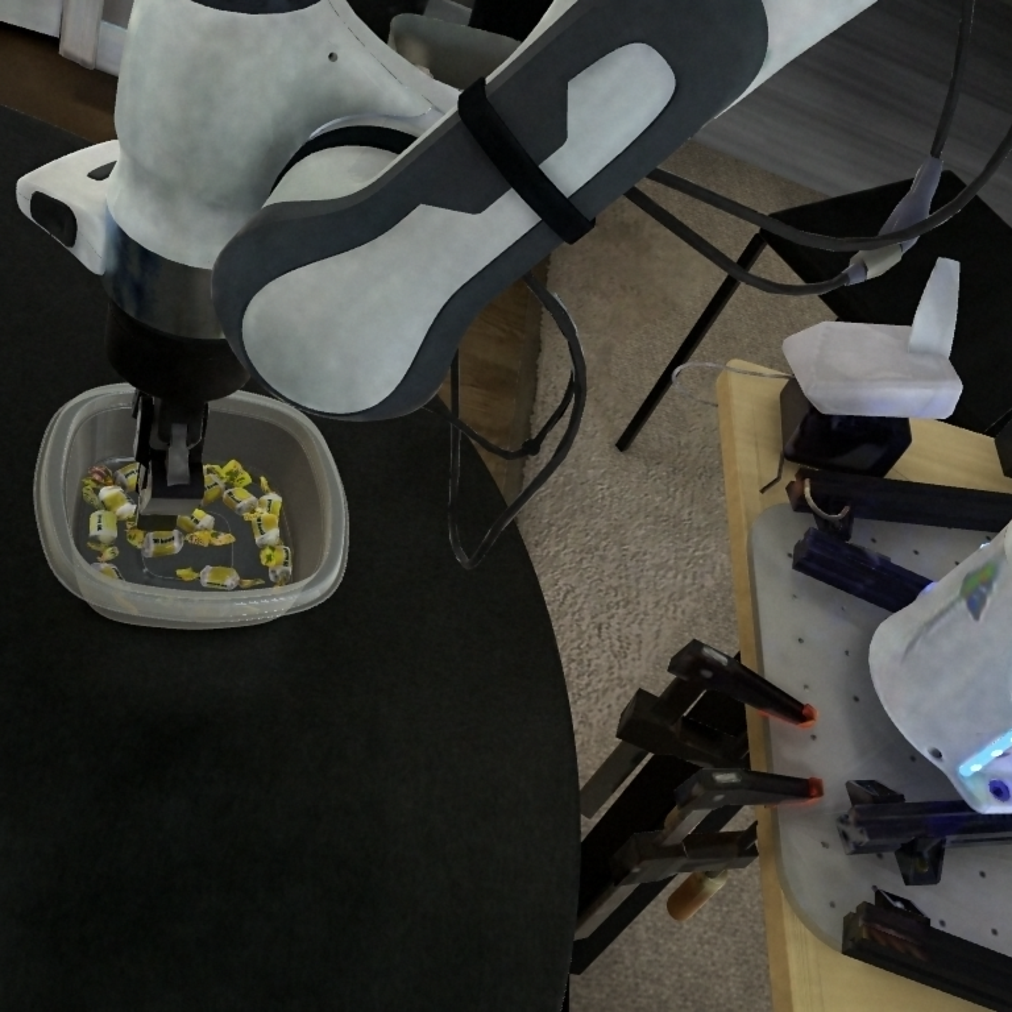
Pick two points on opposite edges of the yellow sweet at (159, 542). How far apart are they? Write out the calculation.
True span ≈ 4.6 cm
Edges: (129, 542), (207, 544)
Span in the image = √((207 - 129)² + (544 - 542)²) = 78 px
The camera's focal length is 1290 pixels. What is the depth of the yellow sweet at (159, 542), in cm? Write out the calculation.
Depth = focal length × true span / span in the image = 1290 × 4.6 / 78 = 76.1 cm
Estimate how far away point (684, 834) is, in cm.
83.3
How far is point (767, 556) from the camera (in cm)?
97.6
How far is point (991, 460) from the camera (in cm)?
119.9
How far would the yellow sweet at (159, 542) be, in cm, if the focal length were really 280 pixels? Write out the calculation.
Depth = focal length × true span / span in the image = 280 × 4.6 / 78 = 16.5 cm
